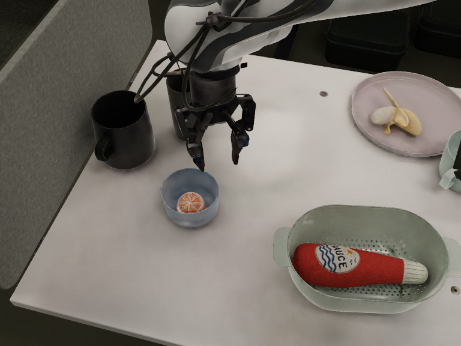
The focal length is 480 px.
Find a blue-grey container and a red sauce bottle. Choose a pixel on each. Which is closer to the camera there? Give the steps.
Blue-grey container: at (170, 190), depth ~ 95.1 cm
Red sauce bottle: at (308, 261), depth ~ 79.4 cm
Depths: 79.4 < 95.1
Closer: red sauce bottle
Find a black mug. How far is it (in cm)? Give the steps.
Position in the image: (131, 137)
Edge pixels: (119, 90), (127, 169)
Span in pixels = sqrt((127 - 119)**2 + (169 - 90)**2) = 79 px
True span ~ 16.4 cm
Depth = focal length * true span / span in pixels = 480 * 16.4 / 79 = 99.6 cm
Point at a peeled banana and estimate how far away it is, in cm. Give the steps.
Position in the image: (406, 116)
Edge pixels: (382, 131), (403, 108)
Span in pixels = sqrt((403 - 382)**2 + (131 - 108)**2) = 31 px
True span ~ 6.7 cm
Depth = focal length * true span / span in pixels = 480 * 6.7 / 31 = 103.7 cm
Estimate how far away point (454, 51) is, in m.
2.118
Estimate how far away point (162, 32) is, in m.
2.269
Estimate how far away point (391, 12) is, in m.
2.101
